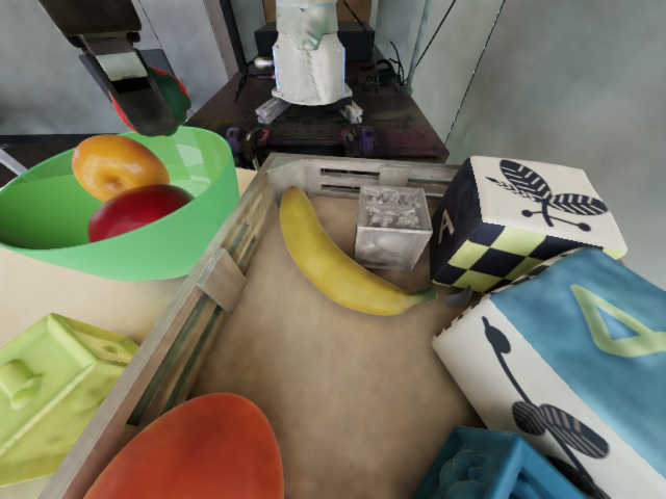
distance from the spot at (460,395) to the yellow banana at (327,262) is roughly 12.3 centimeters
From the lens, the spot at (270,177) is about 21.5 centimeters away.
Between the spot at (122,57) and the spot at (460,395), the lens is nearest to the spot at (122,57).
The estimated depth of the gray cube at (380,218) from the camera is 15.9 centimeters.
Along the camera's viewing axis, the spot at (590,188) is 13.7 centimeters out.
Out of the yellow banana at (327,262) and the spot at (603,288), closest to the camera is the spot at (603,288).
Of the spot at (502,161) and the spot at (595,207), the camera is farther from the spot at (502,161).
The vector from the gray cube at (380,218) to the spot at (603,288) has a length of 11.5 centimeters.
